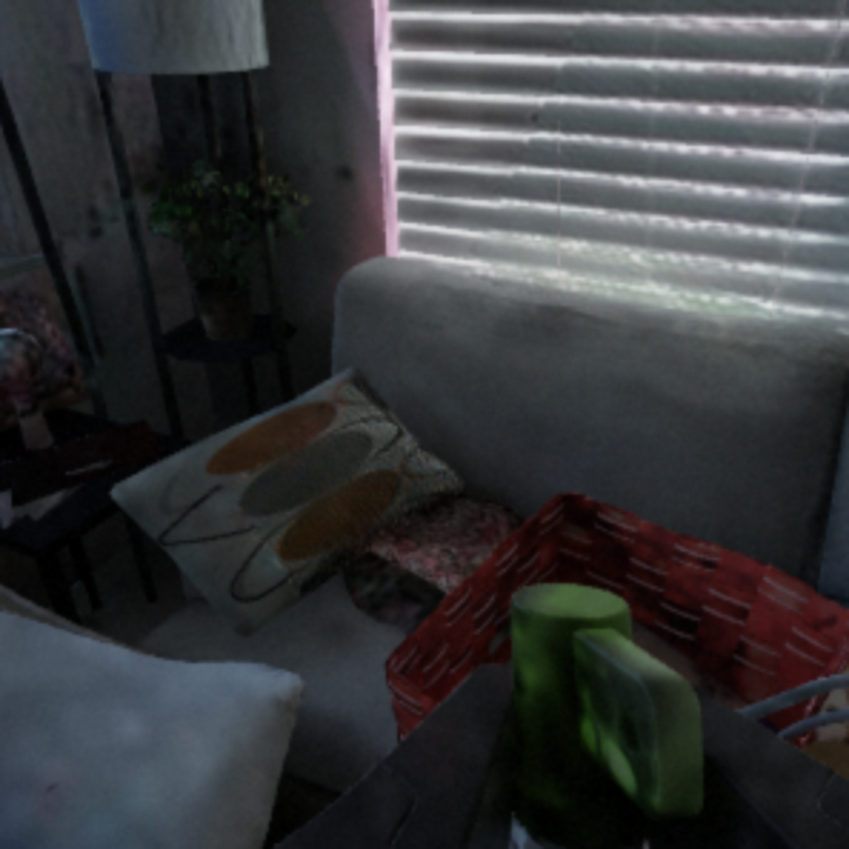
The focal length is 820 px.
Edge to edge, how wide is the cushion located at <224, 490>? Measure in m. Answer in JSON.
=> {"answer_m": 0.261}
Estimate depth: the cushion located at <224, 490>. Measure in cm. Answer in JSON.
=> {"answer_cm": 114.3}
